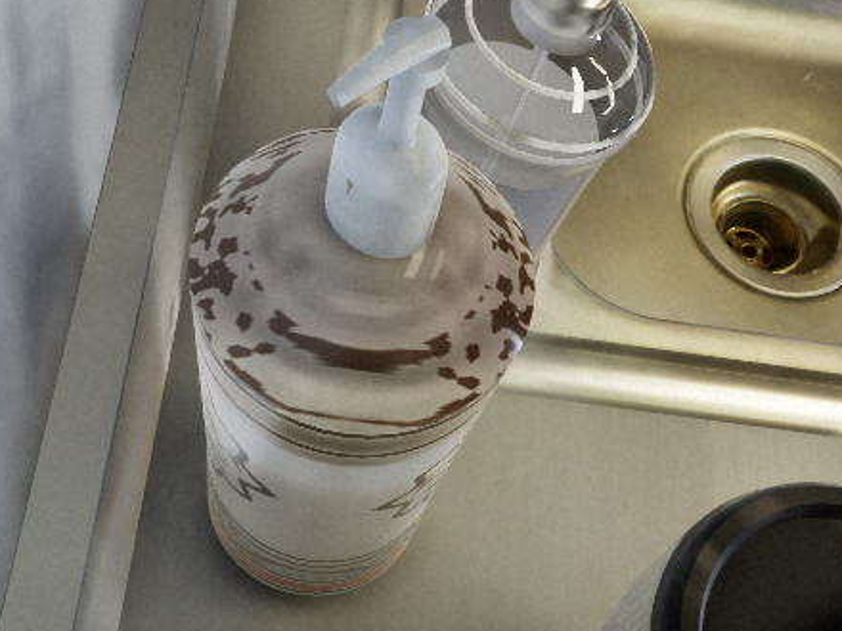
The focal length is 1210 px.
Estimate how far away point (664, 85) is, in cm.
76.8
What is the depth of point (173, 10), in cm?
40.0
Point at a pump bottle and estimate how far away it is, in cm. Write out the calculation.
Pixel: (316, 477)
Endpoints: (199, 371), (522, 343)
Size in the image = sqrt((522 - 199)^2 + (371 - 343)^2) = 324 px
Actual size ≈ 7.8 cm
Depth = focal length * actual size / size in the image = 1210 * 7.8 / 324 = 29.1 cm
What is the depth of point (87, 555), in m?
0.317
